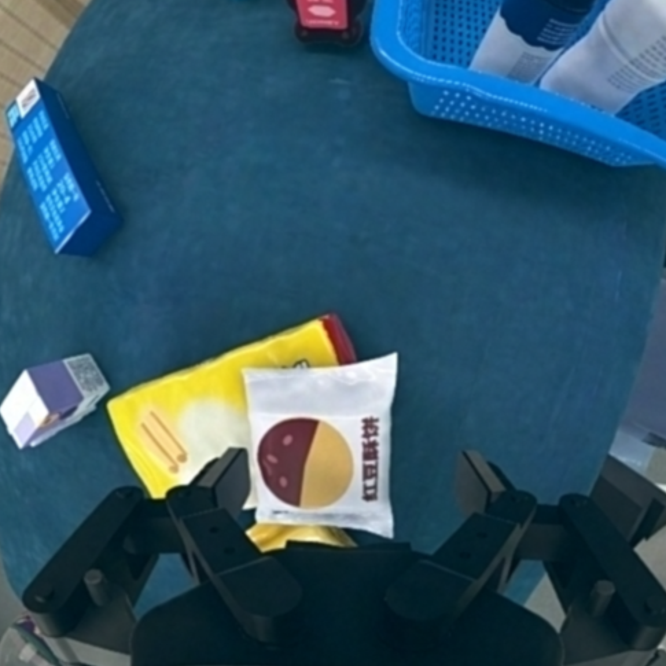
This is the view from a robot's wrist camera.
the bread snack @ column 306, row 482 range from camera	18.2 centimetres.
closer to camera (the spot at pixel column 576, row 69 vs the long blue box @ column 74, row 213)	The spot at pixel column 576, row 69.
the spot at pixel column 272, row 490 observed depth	18.5 centimetres.
